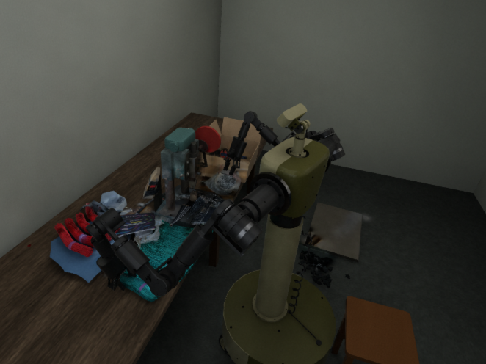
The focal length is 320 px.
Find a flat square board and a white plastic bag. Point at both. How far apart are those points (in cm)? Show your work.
Flat square board: at (344, 229), depth ≈ 276.5 cm
White plastic bag: at (138, 238), depth ≈ 146.8 cm
Offset across the image ≈ 134.0 cm
Depth offset = 276.5 − 146.8 = 129.7 cm
Distance = √(offset across the image² + depth offset²) = √(134.0² + 129.7²) = 186.5 cm
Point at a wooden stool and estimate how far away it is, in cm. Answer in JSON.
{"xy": [387, 346], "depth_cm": 145.3}
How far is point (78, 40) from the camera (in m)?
1.612
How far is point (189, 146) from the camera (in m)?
1.570
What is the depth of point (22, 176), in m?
1.463
